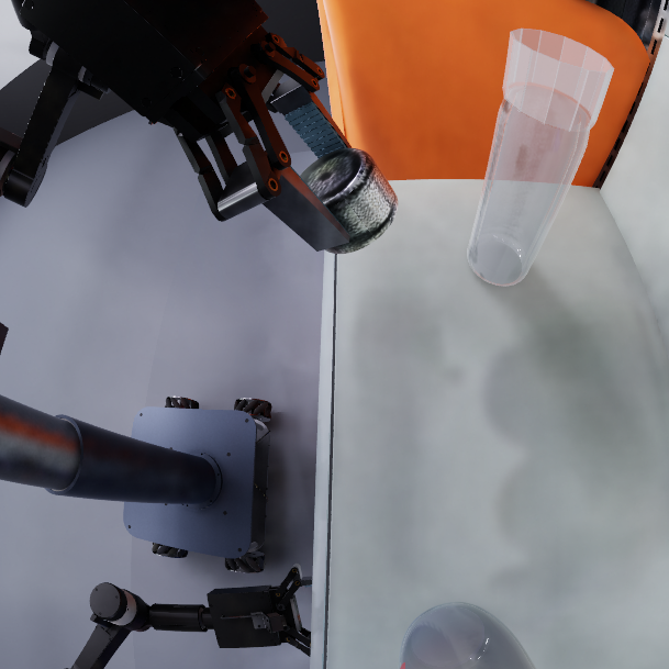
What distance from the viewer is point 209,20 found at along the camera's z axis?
10.7cm

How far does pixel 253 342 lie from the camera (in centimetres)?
149.9

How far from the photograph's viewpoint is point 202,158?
0.146 metres

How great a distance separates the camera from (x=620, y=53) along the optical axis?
16.9 centimetres

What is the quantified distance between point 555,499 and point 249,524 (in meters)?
0.952

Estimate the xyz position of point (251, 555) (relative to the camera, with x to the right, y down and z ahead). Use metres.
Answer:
(-0.280, 0.752, 1.028)

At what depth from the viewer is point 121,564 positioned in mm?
1132

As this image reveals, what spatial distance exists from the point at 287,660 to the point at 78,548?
1.087 metres

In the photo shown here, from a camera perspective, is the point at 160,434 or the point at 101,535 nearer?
the point at 160,434

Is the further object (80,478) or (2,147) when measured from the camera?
(80,478)

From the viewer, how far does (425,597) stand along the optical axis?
0.621 ft

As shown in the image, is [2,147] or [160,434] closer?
[2,147]

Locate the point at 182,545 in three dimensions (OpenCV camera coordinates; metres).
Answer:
(-0.477, 0.671, 0.922)

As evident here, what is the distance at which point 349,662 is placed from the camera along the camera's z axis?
17.3cm

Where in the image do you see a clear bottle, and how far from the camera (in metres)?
[549,104], 0.126 metres

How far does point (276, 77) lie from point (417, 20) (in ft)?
0.865

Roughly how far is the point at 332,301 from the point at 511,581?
0.259 metres

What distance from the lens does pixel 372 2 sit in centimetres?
27.8
